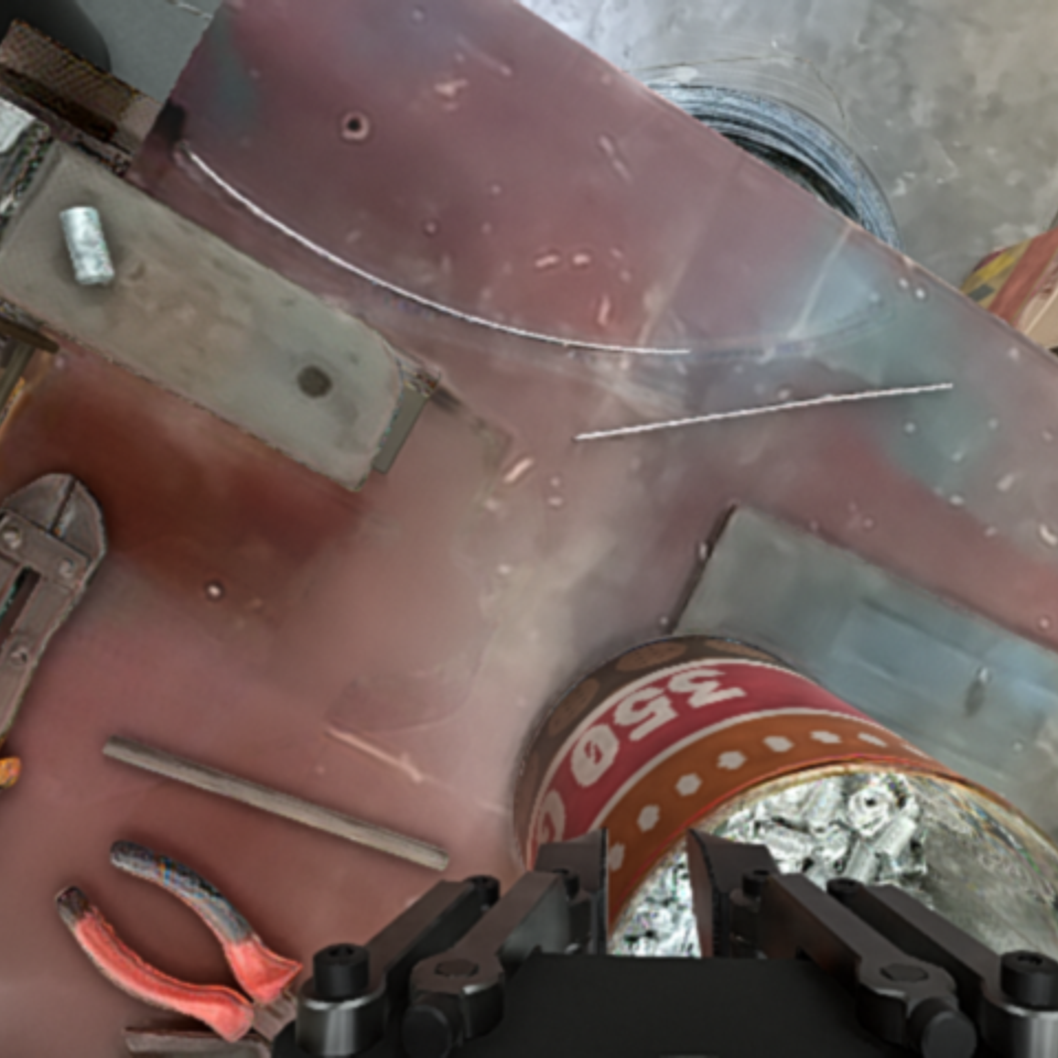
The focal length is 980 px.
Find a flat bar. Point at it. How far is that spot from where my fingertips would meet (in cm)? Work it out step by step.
Where the fingertips would meet: pixel (646, 841), depth ≈ 22.4 cm
Flat bar: pixel (360, 827), depth ≈ 39.1 cm
Forward = object depth - fingertip depth = 39.1 - 22.4 = 16.7 cm
Right of the fingertips ≈ -10.1 cm
Down from the fingertips ≈ 4.8 cm
Distance = √(forward² + right² + down²) = √(16.7² + (-10.1)² + 4.8²) = 20.1 cm
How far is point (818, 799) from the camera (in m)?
0.331
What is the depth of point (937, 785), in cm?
33.0
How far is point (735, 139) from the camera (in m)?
1.226
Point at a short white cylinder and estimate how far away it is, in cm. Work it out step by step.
Position in the image: (95, 263)
Edge pixels: (77, 207), (96, 281)
Span in the image = √((96 - 77)² + (281 - 207)²) = 76 px
Physical span ≈ 2.0 cm
Distance from the camera = focal length · physical span / span in the image = 980 · 2.0 / 76 = 25.8 cm
